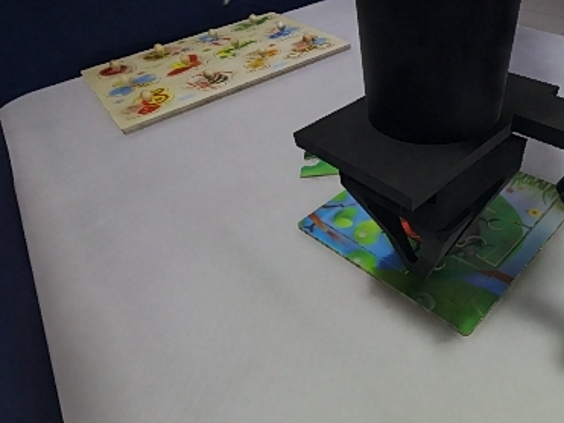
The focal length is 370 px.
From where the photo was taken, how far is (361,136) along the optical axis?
150 mm

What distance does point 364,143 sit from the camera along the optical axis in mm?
145

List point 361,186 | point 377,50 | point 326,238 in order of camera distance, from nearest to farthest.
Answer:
point 377,50 < point 361,186 < point 326,238

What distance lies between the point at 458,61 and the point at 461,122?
0.02 meters

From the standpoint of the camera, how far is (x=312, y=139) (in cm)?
15.6

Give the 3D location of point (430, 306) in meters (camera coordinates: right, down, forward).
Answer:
(0.088, 0.054, 0.194)

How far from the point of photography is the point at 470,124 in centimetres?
12.8

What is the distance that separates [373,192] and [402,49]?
0.202 ft

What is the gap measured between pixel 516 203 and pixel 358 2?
0.603 feet

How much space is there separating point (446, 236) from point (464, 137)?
0.128ft

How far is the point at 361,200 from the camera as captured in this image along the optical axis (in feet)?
0.60

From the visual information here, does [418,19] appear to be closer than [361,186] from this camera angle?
Yes

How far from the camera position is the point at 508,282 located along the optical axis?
188 millimetres

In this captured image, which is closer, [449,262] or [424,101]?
[424,101]

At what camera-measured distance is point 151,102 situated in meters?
0.50

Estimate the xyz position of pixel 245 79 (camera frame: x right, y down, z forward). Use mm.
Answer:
(-28, -154, 500)

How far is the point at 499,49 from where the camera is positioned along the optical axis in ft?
0.38
